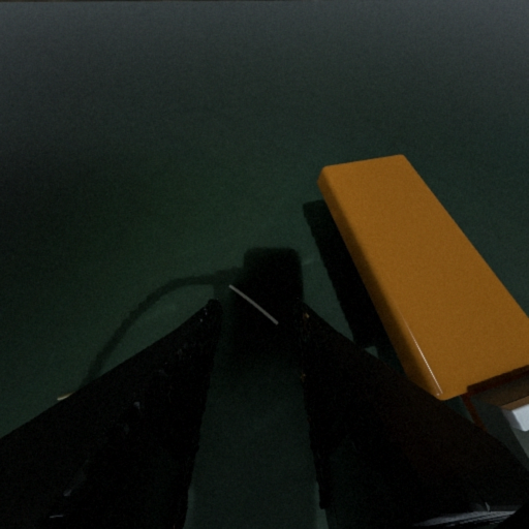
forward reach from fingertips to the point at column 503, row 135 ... 161 millimeters
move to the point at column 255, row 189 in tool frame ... left: 2 millimeters, up: 54 millimeters and forward: 92 millimeters
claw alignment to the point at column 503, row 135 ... right: 281 millimeters and up: 102 millimeters
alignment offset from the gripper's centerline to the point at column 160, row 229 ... left: 78 millimeters and up: 29 millimeters
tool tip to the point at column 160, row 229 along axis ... 58 millimeters
